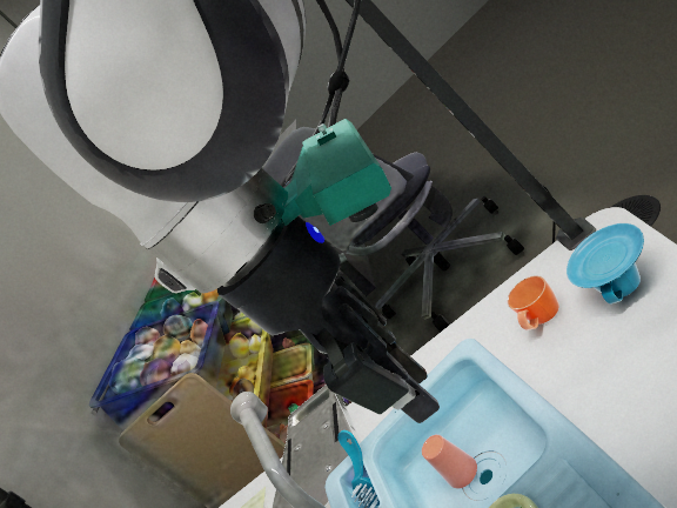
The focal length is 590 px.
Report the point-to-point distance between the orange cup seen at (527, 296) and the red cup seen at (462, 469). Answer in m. 0.289 m.
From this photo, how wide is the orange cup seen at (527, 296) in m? 0.056 m.
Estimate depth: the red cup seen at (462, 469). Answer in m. 0.654 m.
